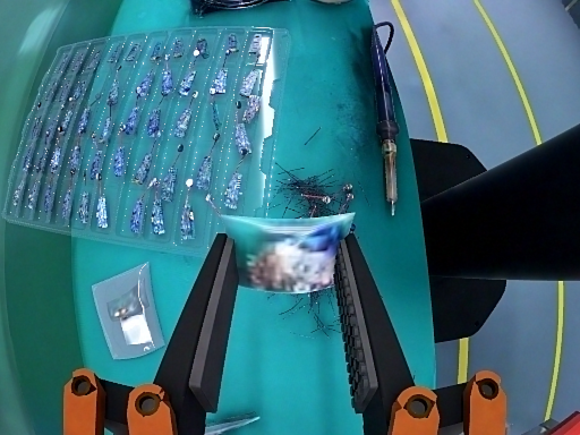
Of the spot at x=449, y=25 and the tweezers near x=231, y=421, the one nearer the lens is the tweezers near x=231, y=421.
In this image, the depth of the small crumpled packet near x=304, y=252 is roughly 0.107 metres.
The distance between the lens and the dark soldering iron near x=390, y=124 is 0.221 metres.
From the look of it, the spot at x=170, y=412 is 0.047 metres from the camera.
The depth of the spot at x=146, y=18 is 0.259 metres.
Between the spot at x=494, y=79 and the spot at x=193, y=230, the one that lies farther from the camera is the spot at x=494, y=79.
